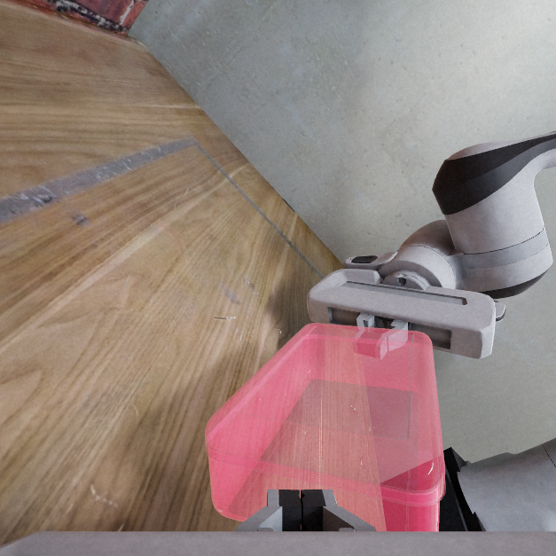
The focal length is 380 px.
Question: Tell me how far into the scene the spot at pixel (195, 46) sits, measured from the camera. Tell me briefly.
Answer: 83.8 centimeters, roughly.

Question: Order the spot at pixel (250, 168) and the spot at pixel (67, 511) by distance to the camera: which is closest? Answer in a sentence.
Answer: Pretty sure it's the spot at pixel (67, 511).

Question: How far into the scene is the spot at pixel (12, 316), counting from the camera? Answer in a sentence.
Answer: It's roughly 23.4 centimeters from the lens.

Question: Which one is less deep in the scene, the spot at pixel (126, 85) or the spot at pixel (395, 11)? Tell me briefly.
Answer: The spot at pixel (126, 85), by the look of it.

Question: How much distance separates the camera from the spot at pixel (540, 364)? Tell me briefly.
Answer: 108.4 centimeters.

Question: Could you tell me how far apart the spot at pixel (395, 11) and the spot at pixel (67, 511) really are? Tell me briefly.
Answer: Close to 95.6 centimeters.

Question: how far is the spot at pixel (540, 364) from the spot at pixel (126, 85) in real life
Answer in a sentence.
Answer: My estimate is 123.9 centimeters.

Question: Straight-line distance, the spot at pixel (250, 168) to the spot at pixel (12, 316)? Tell me briefly.
Answer: Roughly 72.3 centimeters.

